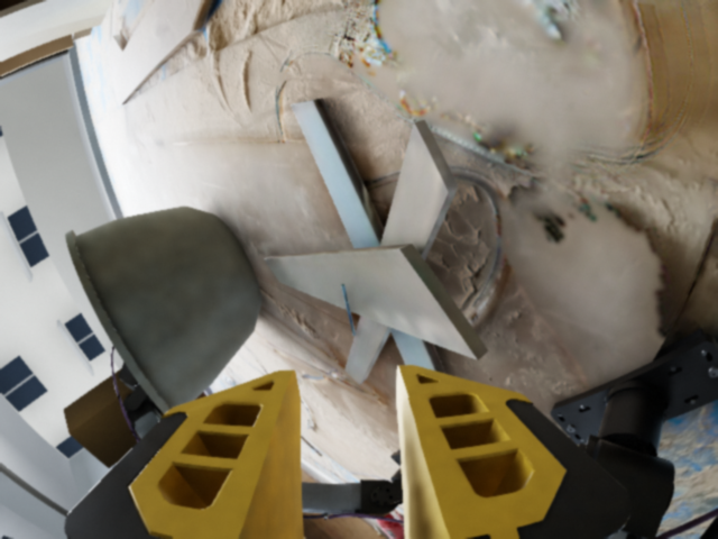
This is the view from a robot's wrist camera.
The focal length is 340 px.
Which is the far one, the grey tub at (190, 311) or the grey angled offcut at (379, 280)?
The grey tub

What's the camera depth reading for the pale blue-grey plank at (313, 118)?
34.3 centimetres

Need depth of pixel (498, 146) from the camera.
24.5 centimetres

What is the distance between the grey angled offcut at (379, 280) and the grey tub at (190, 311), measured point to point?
37.3 centimetres

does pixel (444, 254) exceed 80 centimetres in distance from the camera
Nope

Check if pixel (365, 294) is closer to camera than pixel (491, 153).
Nope

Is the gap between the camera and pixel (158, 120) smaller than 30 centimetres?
Nope

